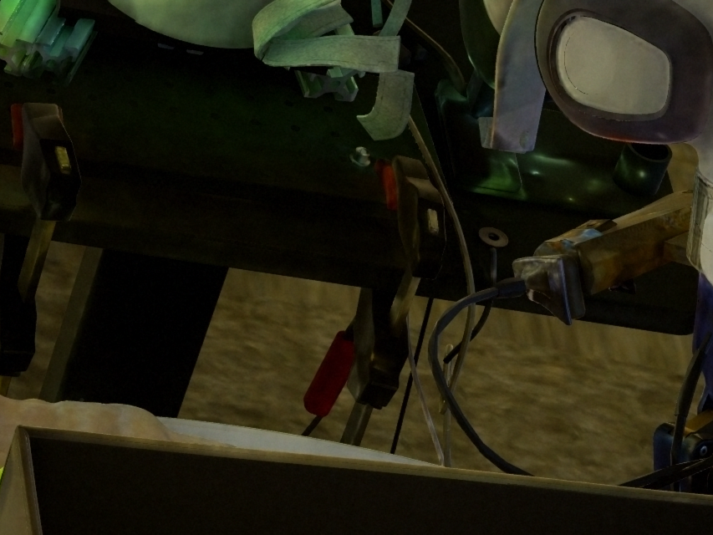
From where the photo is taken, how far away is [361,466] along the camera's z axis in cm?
131.5

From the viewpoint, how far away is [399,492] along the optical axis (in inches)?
52.19

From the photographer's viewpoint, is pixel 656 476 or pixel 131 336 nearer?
pixel 656 476

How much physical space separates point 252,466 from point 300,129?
640 mm

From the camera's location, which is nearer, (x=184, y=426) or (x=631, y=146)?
(x=184, y=426)

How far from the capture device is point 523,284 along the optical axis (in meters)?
1.55

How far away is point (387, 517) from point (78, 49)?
0.61 metres

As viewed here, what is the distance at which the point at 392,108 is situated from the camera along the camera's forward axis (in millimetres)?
1880

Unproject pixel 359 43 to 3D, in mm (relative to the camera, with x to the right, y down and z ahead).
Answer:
(1, -134, 1871)

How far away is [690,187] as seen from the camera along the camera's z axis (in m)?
3.42

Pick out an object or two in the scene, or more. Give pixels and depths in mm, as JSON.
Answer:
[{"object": "cord", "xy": [458, 231], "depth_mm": 1868}, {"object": "washer", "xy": [496, 244], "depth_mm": 1902}]

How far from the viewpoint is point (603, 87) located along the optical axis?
154.6 cm

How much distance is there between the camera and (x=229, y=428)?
5.669ft

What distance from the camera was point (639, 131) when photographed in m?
1.55

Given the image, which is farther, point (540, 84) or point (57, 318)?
point (57, 318)

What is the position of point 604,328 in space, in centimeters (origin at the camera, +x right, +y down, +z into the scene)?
(25.0, 6.1, 316.6)

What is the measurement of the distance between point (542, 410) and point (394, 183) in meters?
1.17

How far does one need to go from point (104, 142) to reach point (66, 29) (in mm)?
87
